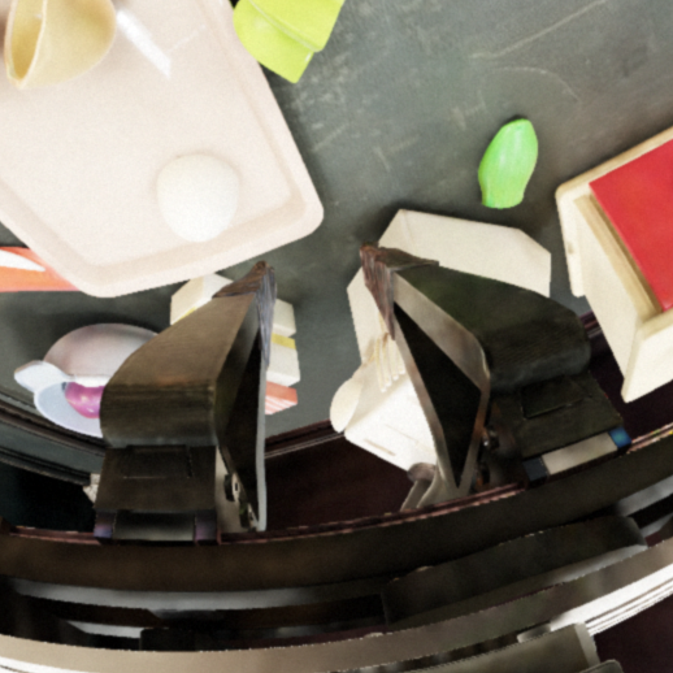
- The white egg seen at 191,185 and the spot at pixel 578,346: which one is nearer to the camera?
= spot at pixel 578,346
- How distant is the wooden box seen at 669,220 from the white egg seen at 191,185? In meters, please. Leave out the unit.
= 0.244
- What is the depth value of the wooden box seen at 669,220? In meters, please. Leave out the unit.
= 0.214
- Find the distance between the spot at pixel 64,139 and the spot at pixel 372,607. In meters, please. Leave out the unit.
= 0.203
